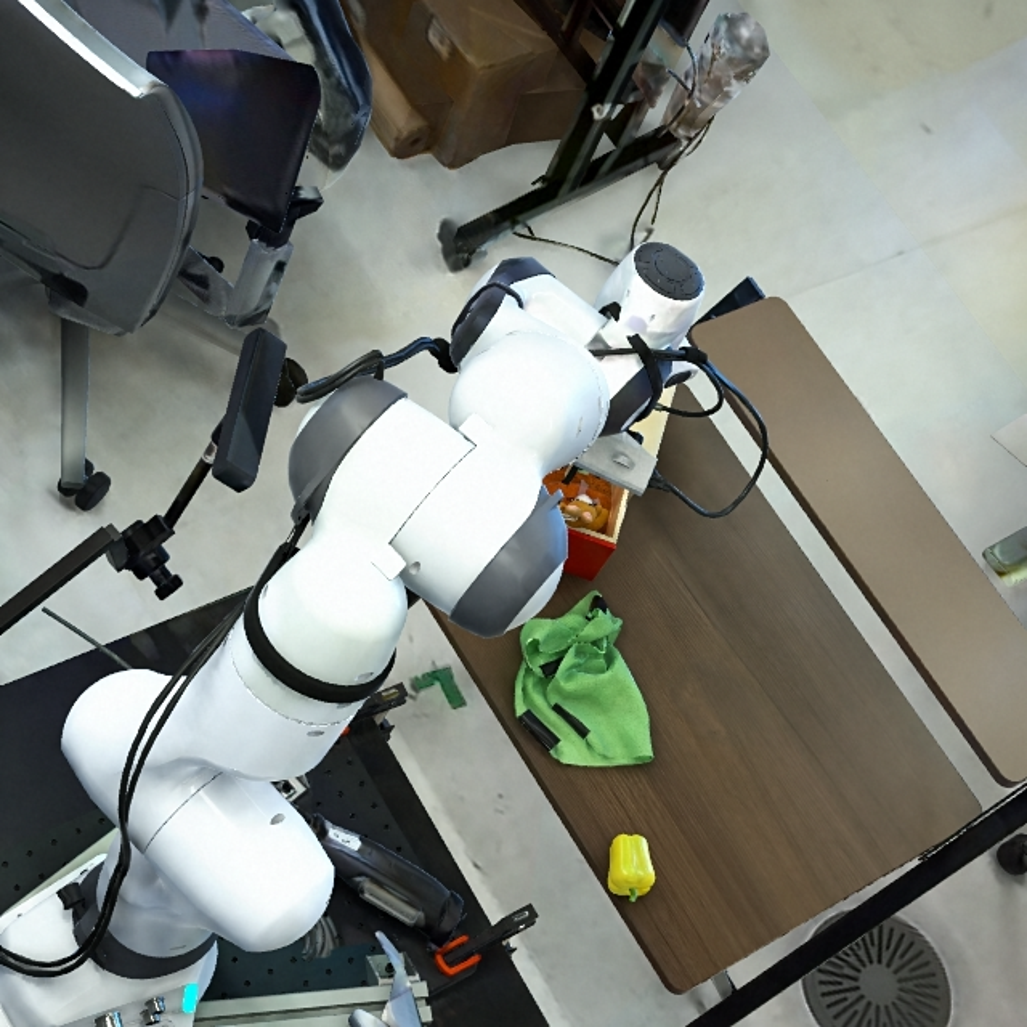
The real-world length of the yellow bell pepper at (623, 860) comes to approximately 0.07m.
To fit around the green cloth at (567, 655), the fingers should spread 0.13m.
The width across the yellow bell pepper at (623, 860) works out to 0.04m.
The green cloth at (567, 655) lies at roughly 2.30m from the camera.
